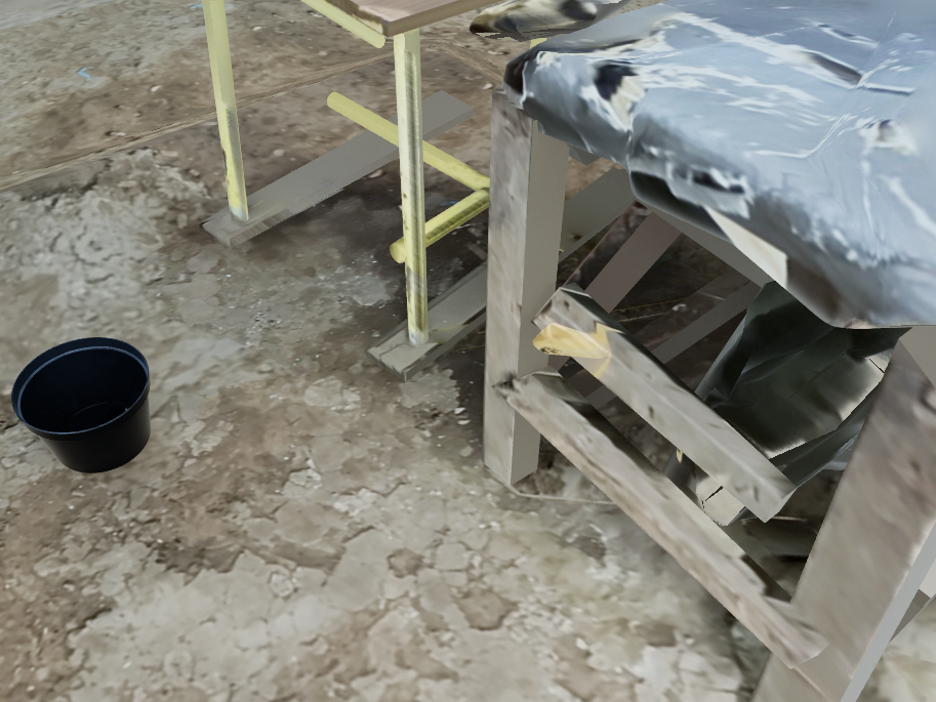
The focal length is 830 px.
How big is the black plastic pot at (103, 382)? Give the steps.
Actual size: about 14.3 cm
Opposite edges: (12, 405), (149, 405)
Size in the image = 149 - 12 = 137 px
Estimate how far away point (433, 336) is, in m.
1.072
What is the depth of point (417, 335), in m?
1.045
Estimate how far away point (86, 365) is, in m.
0.975
